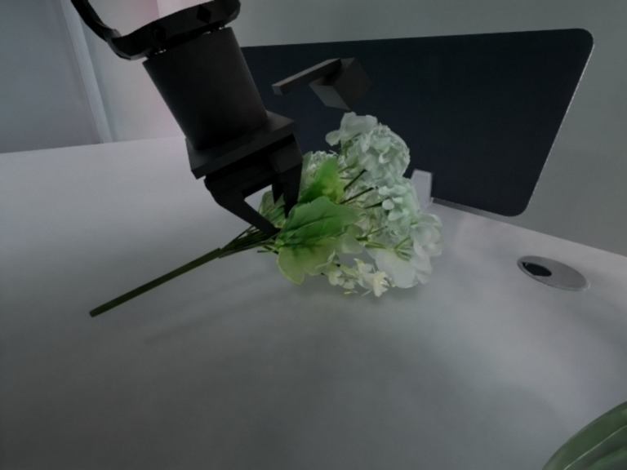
Compute the depth of the grey grommet cap at (568,280) in camera coordinates.
0.329 metres

Depth estimate for the surface at (442,427), please.
0.181 metres

How much distance separates the camera from the surface at (237,265)?
0.328 metres

How far into the scene is the surface at (509,13), counting from the camera?
0.502 metres

The surface at (431,354): more than 0.18 metres from the lens or not? (Y/N)
Y

How much more remote from the camera is the surface at (571,120) than the surface at (256,188)?
0.284 metres

If I'm looking through this camera, how far away is the surface at (33,357)?
0.212 metres

If I drew a straight line from the grey grommet cap at (568,280) to the surface at (237,265), how long would it be?
0.376 metres

